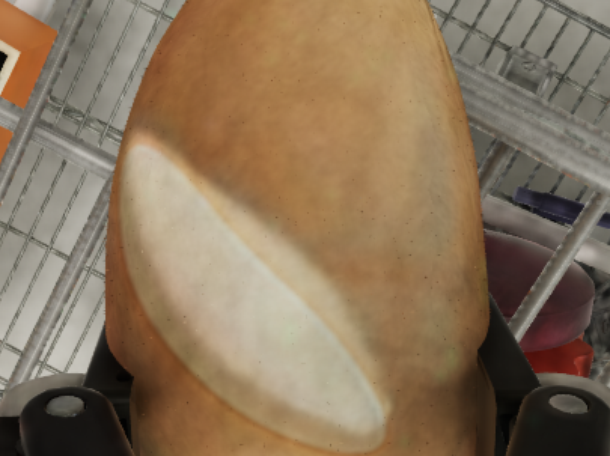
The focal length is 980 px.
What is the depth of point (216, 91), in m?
0.131
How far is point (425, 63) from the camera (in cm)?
13.9
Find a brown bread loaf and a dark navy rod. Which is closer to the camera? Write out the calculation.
Brown bread loaf: at (285, 121), depth ≈ 12.9 cm
Dark navy rod: at (552, 202), depth ≈ 76.1 cm
Depths: 12.9 < 76.1
Closer to the camera: brown bread loaf
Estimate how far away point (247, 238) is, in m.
0.127
